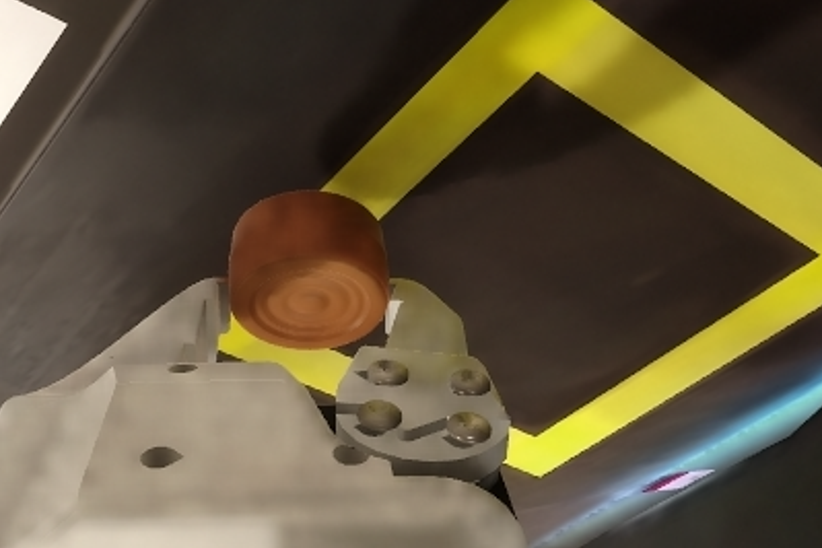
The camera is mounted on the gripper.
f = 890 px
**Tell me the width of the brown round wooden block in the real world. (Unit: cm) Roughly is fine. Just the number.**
3

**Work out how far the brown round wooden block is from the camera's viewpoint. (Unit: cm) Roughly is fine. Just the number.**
17

